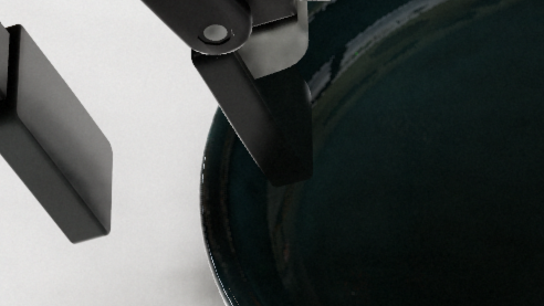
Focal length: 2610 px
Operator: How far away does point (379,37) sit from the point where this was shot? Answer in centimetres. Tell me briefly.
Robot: It's roughly 50.3 cm from the lens.
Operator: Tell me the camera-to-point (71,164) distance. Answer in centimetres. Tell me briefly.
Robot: 45.0 cm from the camera.
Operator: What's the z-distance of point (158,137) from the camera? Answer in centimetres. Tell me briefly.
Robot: Its depth is about 51.0 cm.
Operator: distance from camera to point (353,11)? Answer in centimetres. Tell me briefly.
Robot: 49.8 cm.
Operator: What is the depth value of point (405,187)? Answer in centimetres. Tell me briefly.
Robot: Looks like 48.5 cm.
